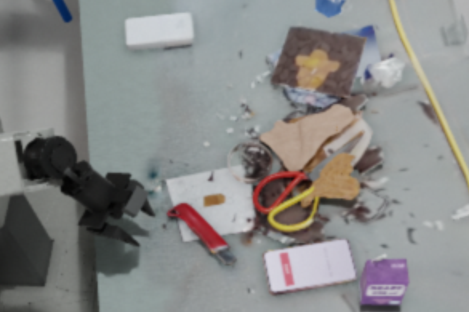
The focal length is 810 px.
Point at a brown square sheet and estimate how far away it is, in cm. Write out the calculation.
Pixel: (316, 66)
Endpoints: (280, 53), (358, 68)
Size in the image = √((358 - 280)² + (68 - 53)²) = 79 px
Actual size ≈ 15.9 cm
Depth = focal length · actual size / size in the image = 810 · 15.9 / 79 = 163.0 cm
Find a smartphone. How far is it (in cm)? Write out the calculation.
Pixel: (309, 260)
Endpoints: (265, 273), (353, 259)
Size in the image = √((353 - 265)² + (273 - 259)²) = 89 px
Actual size ≈ 15.3 cm
Depth = focal length · actual size / size in the image = 810 · 15.3 / 89 = 139.2 cm
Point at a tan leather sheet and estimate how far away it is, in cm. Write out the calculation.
Pixel: (308, 133)
Endpoints: (278, 155), (335, 104)
Size in the image = √((335 - 278)² + (155 - 104)²) = 76 px
Actual size ≈ 14.6 cm
Depth = focal length · actual size / size in the image = 810 · 14.6 / 76 = 155.6 cm
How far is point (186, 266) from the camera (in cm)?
140.4
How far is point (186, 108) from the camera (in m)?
1.571
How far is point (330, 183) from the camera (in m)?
1.439
